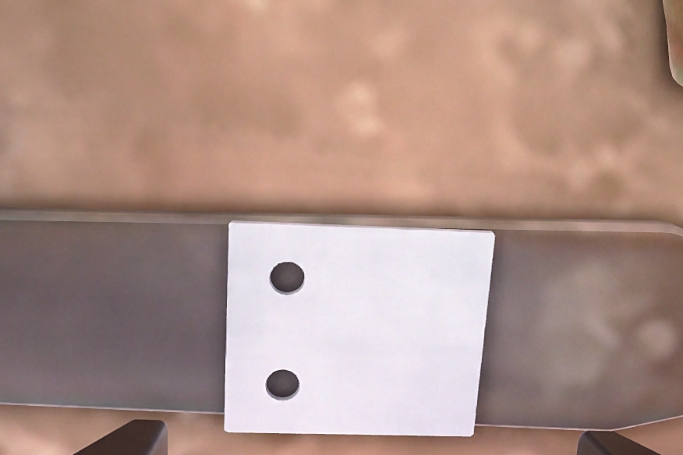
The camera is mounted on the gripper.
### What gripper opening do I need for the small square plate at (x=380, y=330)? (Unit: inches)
approximately 1.7 inches

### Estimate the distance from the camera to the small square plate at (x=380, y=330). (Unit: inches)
approximately 5.8 inches

